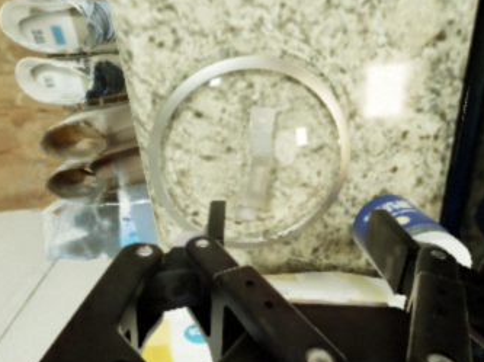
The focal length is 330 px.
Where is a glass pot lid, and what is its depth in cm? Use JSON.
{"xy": [244, 121], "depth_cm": 26.9}
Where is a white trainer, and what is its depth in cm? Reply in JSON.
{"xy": [85, 79], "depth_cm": 61.6}
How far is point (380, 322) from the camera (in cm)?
8.9
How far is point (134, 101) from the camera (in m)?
0.270
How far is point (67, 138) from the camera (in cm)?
60.9
